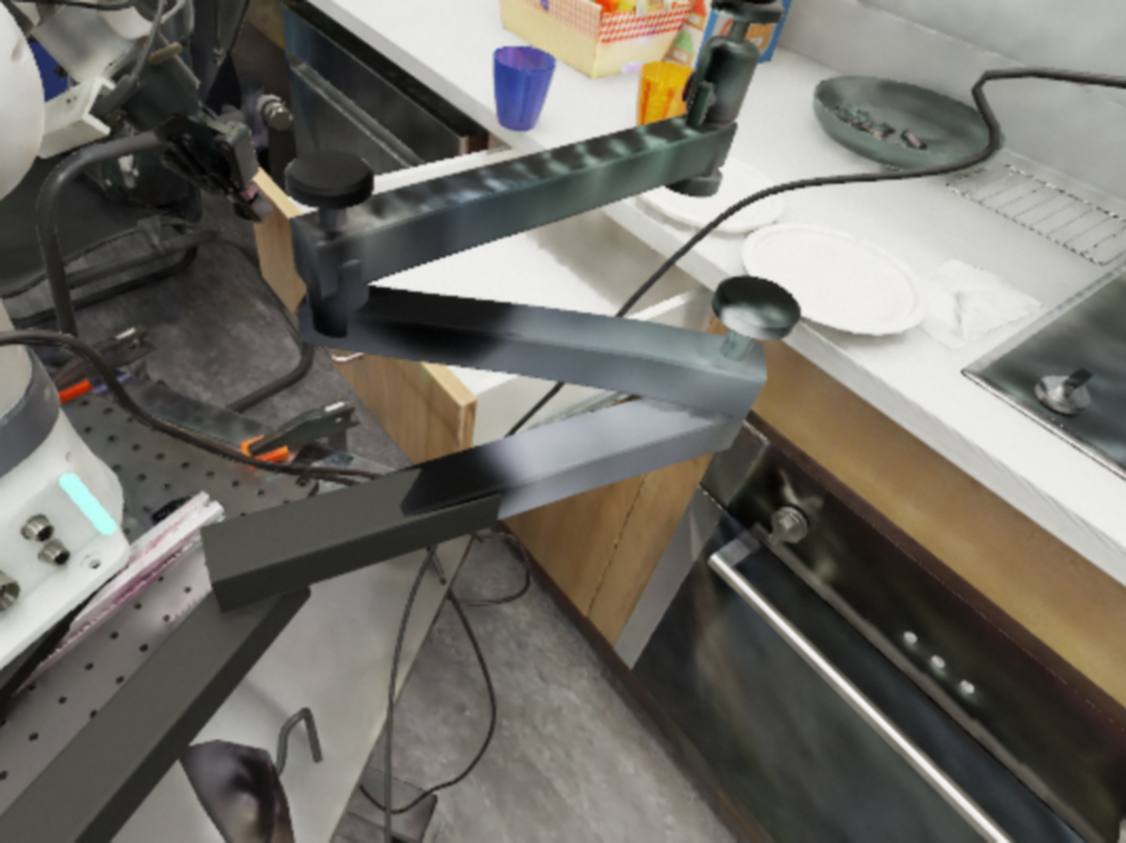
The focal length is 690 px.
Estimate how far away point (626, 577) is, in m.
1.11
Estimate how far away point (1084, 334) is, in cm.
68.9
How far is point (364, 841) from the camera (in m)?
1.09
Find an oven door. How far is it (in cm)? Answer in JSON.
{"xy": [774, 740], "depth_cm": 92.1}
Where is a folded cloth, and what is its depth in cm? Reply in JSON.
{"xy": [966, 320], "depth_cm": 68.2}
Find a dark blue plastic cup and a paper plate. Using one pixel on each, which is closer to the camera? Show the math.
Dark blue plastic cup: at (518, 77), depth ~ 81.6 cm
Paper plate: at (848, 288), depth ~ 68.7 cm
Compare the depths: 68.7 < 81.6
Closer: paper plate
